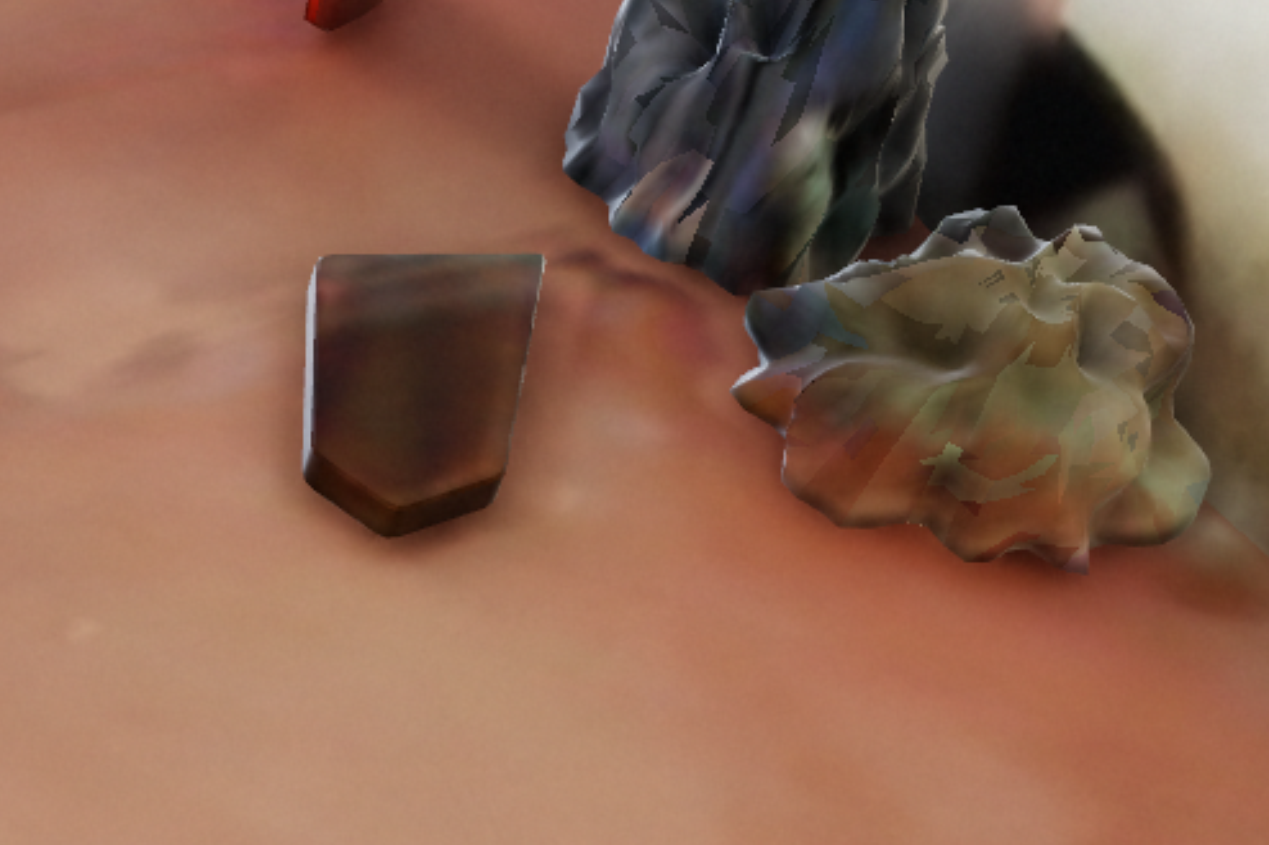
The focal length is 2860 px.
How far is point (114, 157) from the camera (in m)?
0.590
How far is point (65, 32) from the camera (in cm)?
62.2
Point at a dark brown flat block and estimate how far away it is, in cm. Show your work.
Location: (440, 348)
Edges: (305, 392), (518, 398)
Span in the image = √((518 - 305)² + (398 - 392)²) = 213 px
Physical span ≈ 4.3 cm
Depth = focal length × physical span / span in the image = 2860 × 4.3 / 213 = 57.7 cm
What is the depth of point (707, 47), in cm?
63.0
